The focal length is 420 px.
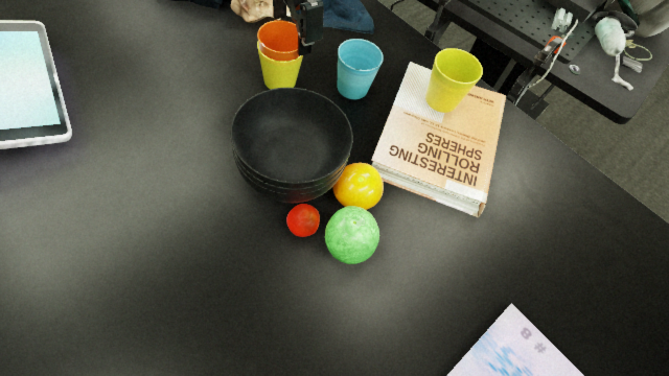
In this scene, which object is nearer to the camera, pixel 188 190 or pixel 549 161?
pixel 188 190

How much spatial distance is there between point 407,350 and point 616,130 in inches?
72.14

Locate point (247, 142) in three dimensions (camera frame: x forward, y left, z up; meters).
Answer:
(0.630, 0.130, 0.068)

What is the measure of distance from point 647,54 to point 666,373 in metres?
0.622

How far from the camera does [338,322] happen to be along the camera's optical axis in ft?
1.848

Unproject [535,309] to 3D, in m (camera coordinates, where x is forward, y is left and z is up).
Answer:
(0.611, -0.290, -0.175)

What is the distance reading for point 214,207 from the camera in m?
0.625

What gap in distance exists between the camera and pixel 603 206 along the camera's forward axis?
0.726 metres

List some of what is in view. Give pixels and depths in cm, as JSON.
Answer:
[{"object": "orange book", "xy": [410, 136], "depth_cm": 69.1}, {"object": "blue cup", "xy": [366, 55], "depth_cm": 75.4}, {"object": "black bowl", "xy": [296, 137], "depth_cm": 66.7}, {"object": "green ball", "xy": [351, 225], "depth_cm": 55.8}, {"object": "orange cup", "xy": [279, 43], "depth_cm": 73.3}, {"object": "yellow cup", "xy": [456, 65], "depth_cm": 70.8}]

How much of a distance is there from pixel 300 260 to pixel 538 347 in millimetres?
341

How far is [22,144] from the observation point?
58.7cm

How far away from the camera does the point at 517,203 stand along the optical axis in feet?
2.312

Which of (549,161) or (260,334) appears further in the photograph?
(549,161)

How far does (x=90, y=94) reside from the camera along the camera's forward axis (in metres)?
0.698

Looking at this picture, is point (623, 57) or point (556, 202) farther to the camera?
point (623, 57)

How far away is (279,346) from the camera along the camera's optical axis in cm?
53.8

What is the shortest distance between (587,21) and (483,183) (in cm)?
50.1

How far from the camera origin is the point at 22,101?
61.8cm
